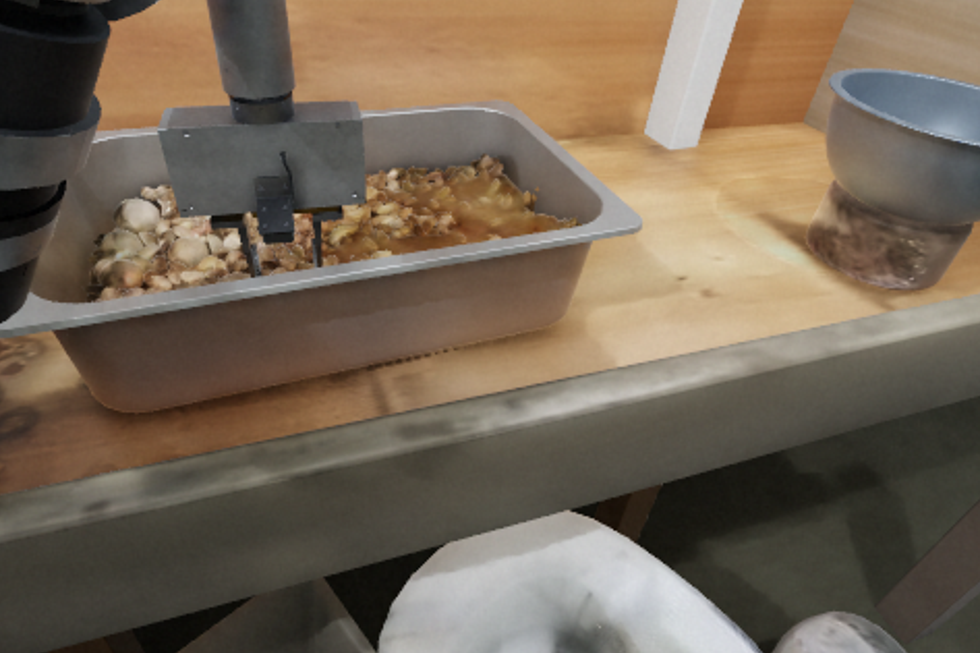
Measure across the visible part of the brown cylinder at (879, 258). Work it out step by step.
True size ~ 8.8 cm
Endpoints: (872, 285), (893, 215)
Size in pixels = sqrt((893 - 872)**2 + (285 - 215)**2) = 73 px
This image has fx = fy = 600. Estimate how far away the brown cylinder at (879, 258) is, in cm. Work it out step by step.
Depth = focal length * true size / size in pixels = 600 * 8.8 / 73 = 72.3 cm
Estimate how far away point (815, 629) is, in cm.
99.7
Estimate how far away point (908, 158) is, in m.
0.643
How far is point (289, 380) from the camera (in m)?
0.550
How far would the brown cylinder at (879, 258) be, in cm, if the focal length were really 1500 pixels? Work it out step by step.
Depth = focal length * true size / size in pixels = 1500 * 8.8 / 73 = 180.8 cm
